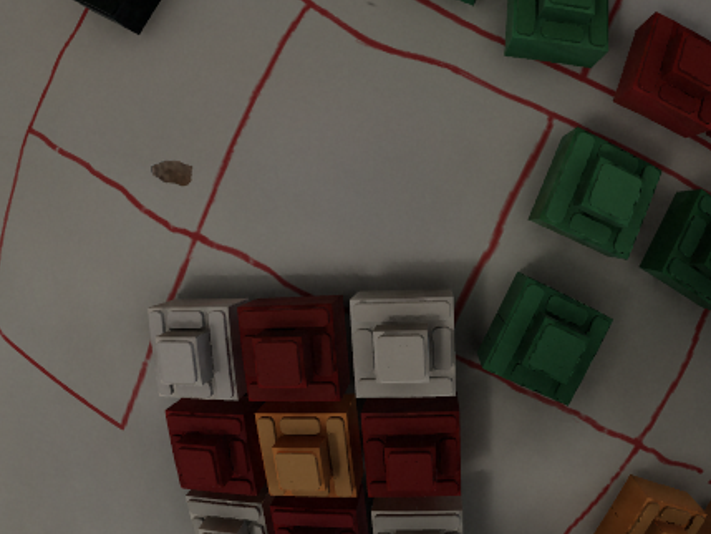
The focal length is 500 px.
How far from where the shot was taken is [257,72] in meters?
0.172

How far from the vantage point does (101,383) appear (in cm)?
19.4

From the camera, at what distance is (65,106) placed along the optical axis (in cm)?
18.7

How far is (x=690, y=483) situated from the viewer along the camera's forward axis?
0.158 meters

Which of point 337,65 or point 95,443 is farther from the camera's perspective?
point 95,443

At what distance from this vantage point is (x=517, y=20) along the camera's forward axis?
0.446 ft

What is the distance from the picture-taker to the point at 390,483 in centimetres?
14.5

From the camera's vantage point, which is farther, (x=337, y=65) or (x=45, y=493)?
(x=45, y=493)

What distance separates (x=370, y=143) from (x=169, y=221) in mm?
81

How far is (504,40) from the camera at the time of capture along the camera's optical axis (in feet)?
0.516

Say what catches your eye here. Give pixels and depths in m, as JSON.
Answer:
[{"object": "green block", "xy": [562, 24], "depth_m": 0.134}, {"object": "red block", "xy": [688, 87], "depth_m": 0.126}]

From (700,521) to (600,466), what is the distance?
48 mm

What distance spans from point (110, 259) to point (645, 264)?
20.4cm

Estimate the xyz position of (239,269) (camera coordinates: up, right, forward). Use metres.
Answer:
(-0.001, -0.042, 0.179)

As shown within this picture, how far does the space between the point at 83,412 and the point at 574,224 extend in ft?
0.700

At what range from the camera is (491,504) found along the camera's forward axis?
0.565 ft

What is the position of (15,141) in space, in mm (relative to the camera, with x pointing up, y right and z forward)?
(57, -162, 193)
